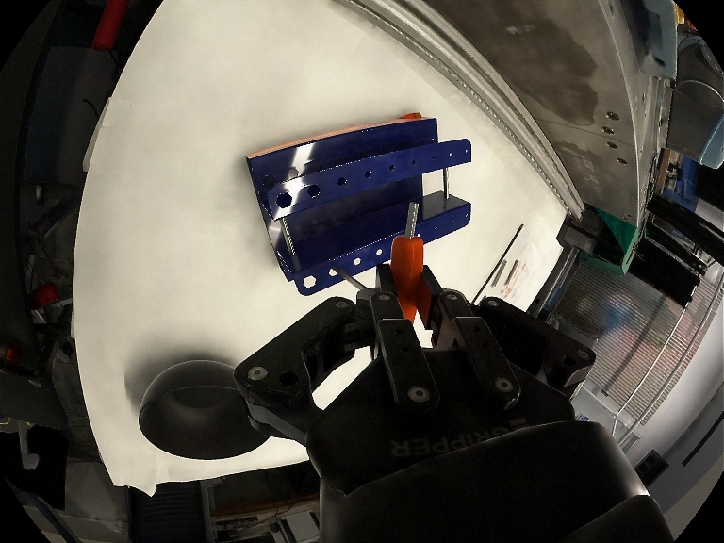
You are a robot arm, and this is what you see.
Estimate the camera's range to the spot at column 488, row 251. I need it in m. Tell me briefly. Close to 0.472 m.
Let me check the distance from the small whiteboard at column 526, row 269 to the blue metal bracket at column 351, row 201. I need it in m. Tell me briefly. Around 0.486 m.
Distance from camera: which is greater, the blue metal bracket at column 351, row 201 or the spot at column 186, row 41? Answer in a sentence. My answer is the blue metal bracket at column 351, row 201.
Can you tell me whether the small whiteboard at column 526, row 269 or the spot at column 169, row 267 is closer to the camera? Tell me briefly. Closer: the spot at column 169, row 267
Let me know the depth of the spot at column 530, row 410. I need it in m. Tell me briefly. Approximately 0.066 m.
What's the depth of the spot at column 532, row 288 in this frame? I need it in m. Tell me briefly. 0.653 m.
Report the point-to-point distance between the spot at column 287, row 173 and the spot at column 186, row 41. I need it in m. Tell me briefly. About 0.152 m, straight-line.
